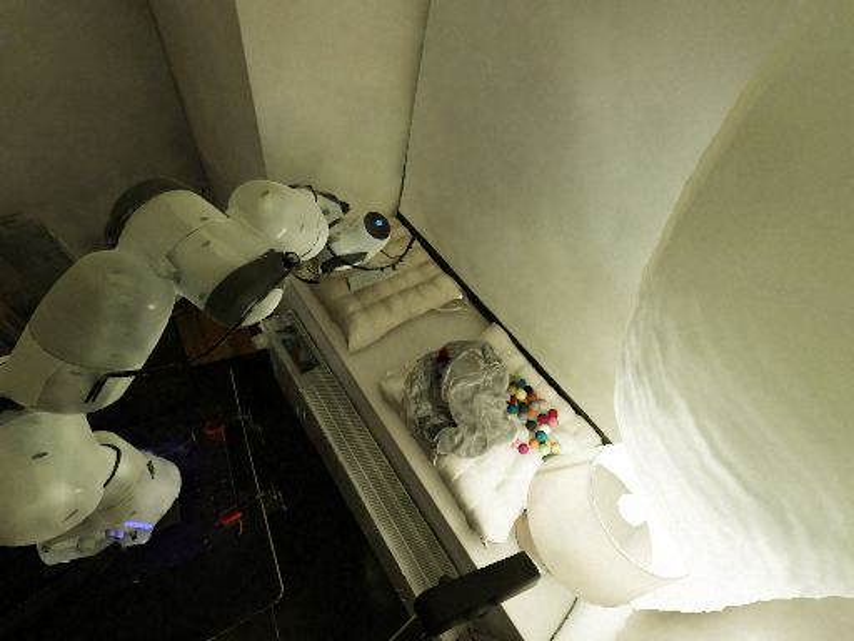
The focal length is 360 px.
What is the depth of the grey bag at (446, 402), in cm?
88.9
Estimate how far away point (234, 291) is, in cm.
41.8
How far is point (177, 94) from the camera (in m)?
1.54
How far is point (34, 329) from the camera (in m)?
0.36
